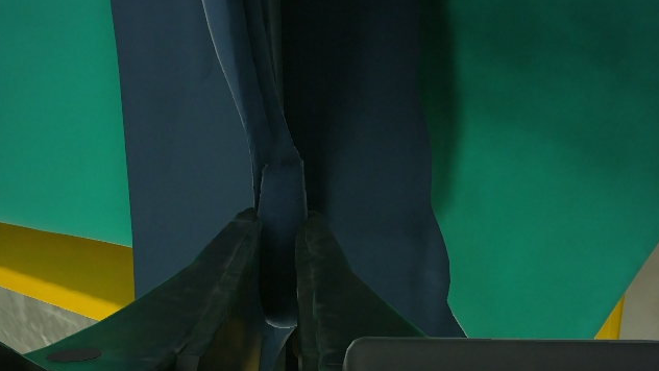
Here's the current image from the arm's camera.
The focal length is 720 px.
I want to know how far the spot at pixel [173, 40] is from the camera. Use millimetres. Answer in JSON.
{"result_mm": 217}
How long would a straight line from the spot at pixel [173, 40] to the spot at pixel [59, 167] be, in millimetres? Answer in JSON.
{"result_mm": 90}
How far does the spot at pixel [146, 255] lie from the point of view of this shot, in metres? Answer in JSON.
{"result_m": 0.250}
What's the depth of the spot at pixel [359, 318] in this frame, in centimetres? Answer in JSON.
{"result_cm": 9.1}
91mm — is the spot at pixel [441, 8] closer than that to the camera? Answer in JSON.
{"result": false}
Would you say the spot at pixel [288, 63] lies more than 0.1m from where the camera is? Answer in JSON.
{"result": true}
